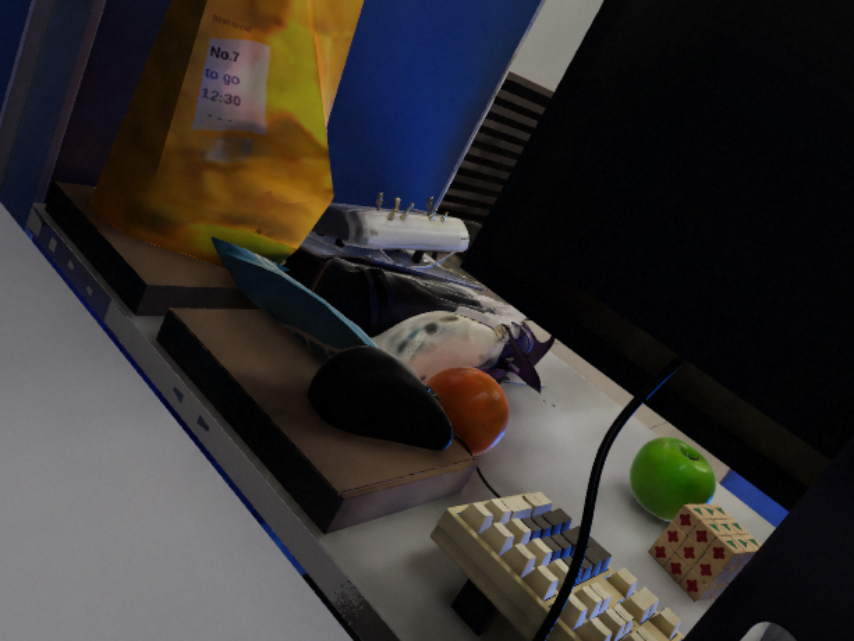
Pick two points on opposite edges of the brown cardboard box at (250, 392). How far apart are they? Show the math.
True size ≈ 24.3 cm
Opposite edges: (159, 330), (416, 505)
Apparent size = √((416 − 159)² + (505 − 330)²) = 311 px
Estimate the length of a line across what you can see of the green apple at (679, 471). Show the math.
True size ≈ 7.7 cm
Opposite edges: (632, 493), (706, 459)
Apparent size = √((706 − 632)² + (493 − 459)²) = 81 px
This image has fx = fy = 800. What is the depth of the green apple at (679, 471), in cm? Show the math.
Depth = focal length × true size ÷ apparent size = 800 × 7.7 ÷ 81 = 76.0 cm
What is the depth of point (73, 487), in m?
0.46
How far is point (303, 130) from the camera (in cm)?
72.0
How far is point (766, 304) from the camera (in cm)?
43.9
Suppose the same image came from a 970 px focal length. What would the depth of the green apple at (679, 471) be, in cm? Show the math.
Depth = focal length × true size ÷ apparent size = 970 × 7.7 ÷ 81 = 92.2 cm
